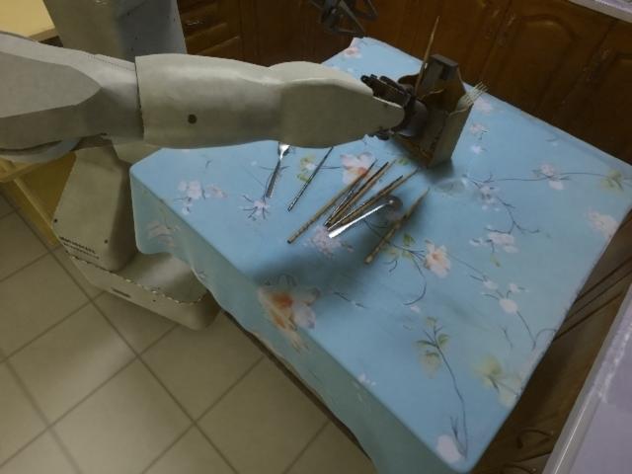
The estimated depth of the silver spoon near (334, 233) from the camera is 73.3 cm.
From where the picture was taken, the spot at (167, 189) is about 77.4 cm away.
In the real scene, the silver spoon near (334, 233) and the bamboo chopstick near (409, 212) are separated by 15.8 cm, point to point.
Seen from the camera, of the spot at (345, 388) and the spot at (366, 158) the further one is the spot at (366, 158).
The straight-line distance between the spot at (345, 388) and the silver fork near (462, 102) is 58.0 cm.
